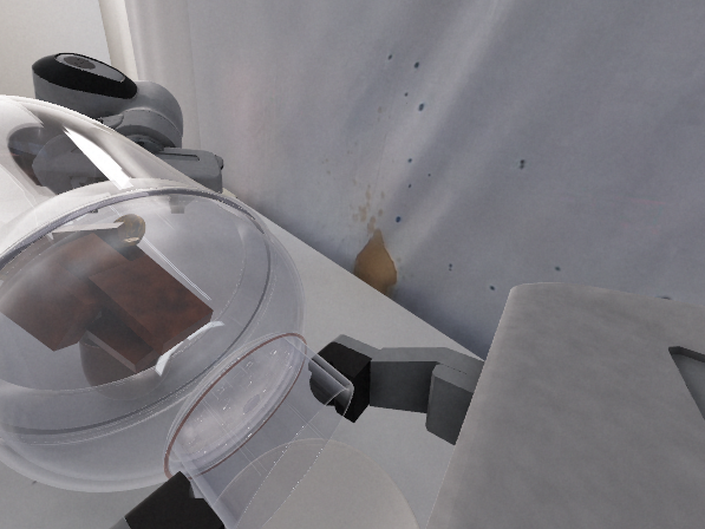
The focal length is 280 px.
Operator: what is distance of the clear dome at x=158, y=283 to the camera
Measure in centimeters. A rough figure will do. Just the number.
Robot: 6
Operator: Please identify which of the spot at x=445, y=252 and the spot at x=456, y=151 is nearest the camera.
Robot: spot at x=456, y=151
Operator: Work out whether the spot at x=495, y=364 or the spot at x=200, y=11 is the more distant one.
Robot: spot at x=200, y=11
